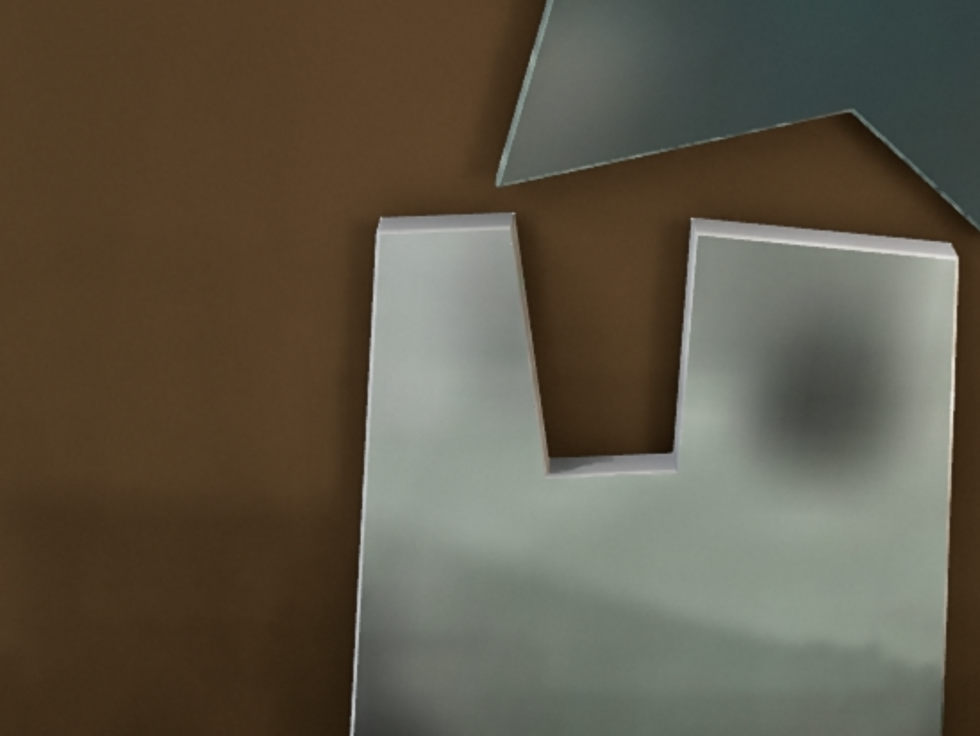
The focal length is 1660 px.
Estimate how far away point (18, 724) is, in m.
0.152
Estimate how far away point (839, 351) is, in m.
0.133
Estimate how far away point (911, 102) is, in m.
0.124
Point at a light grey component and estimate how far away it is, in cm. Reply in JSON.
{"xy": [729, 722], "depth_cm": 14.8}
